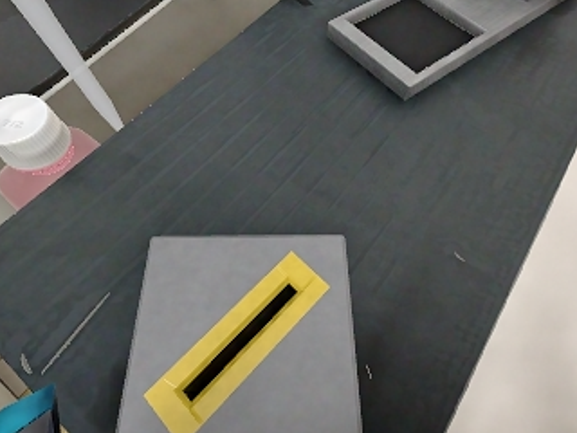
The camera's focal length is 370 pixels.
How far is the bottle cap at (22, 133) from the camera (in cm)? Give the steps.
Actual span: about 3.9 cm
Edge pixels: (0, 156), (48, 108)
Span in the image = sqrt((48 - 0)^2 + (156 - 108)^2) = 68 px
Depth = focal length * actual span / span in the image = 370 * 3.9 / 68 = 21.2 cm
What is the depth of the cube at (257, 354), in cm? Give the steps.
Actual span: about 6.9 cm
Edge pixels: (130, 357), (355, 353)
Span in the image = sqrt((355 - 130)^2 + (357 - 353)^2) = 225 px
Depth = focal length * actual span / span in the image = 370 * 6.9 / 225 = 11.3 cm
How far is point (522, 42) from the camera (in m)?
0.286
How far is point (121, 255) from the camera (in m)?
0.201
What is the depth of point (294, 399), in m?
0.106
